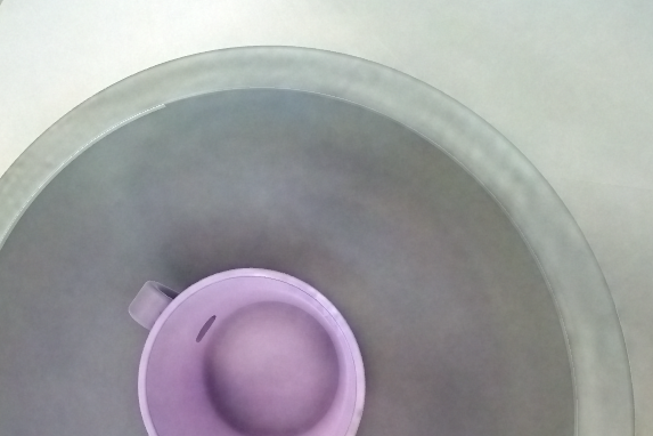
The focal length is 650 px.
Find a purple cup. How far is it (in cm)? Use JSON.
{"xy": [270, 353], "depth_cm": 19.9}
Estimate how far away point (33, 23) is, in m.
0.174
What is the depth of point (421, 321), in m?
0.185
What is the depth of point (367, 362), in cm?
19.6
